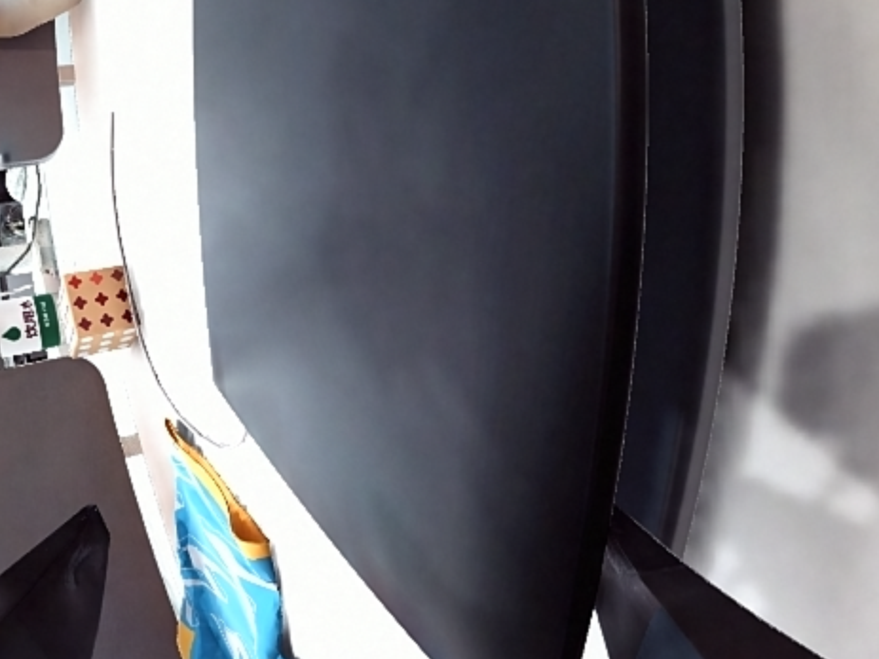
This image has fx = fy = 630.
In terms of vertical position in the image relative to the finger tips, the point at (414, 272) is further up.
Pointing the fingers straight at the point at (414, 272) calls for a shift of 0.6 inches to the right and 1.3 inches up.
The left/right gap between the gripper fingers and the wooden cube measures 9.2 inches to the left.
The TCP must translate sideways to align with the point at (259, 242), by 1.3 inches to the left.
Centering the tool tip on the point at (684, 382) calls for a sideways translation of 2.8 inches to the right.
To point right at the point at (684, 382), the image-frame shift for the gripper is up.
